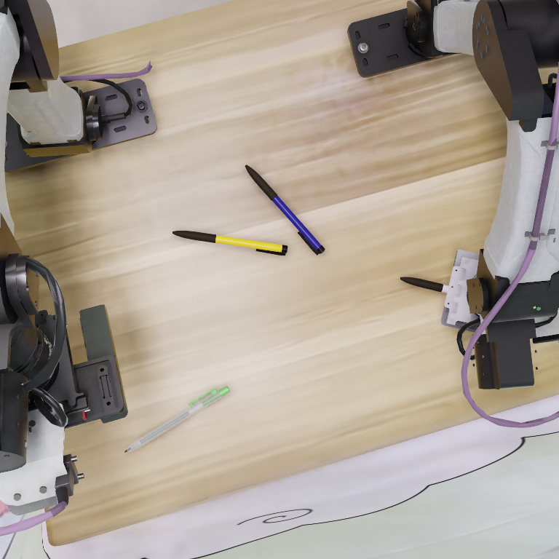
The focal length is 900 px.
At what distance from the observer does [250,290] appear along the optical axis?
1144 mm

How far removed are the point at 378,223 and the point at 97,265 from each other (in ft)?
1.178

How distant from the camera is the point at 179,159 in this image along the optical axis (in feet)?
3.735

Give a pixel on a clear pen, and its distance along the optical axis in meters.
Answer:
(197, 407), 1.129 meters

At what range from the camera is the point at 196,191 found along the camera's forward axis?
3.740 feet

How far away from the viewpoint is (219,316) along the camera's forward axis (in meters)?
1.142

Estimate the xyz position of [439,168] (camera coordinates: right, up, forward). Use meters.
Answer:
(0.205, 0.142, 1.159)

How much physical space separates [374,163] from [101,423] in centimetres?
47.6

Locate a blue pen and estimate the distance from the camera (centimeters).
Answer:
(311, 243), 114.1 centimeters

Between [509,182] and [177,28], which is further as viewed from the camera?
[177,28]

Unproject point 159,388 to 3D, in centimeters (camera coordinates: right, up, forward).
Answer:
(-15.1, -13.7, 113.7)

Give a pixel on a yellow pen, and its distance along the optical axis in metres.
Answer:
[271,247], 1.135 metres

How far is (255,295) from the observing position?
1.144m

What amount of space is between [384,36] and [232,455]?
56.1 cm

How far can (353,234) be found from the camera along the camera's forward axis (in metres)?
1.152

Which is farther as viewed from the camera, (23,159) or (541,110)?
(23,159)

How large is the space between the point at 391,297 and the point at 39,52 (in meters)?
0.589

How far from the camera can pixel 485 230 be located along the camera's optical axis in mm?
1162

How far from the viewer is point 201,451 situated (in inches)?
44.89

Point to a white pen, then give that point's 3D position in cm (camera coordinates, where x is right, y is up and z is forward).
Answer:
[445,288], at (21.1, -1.2, 114.9)
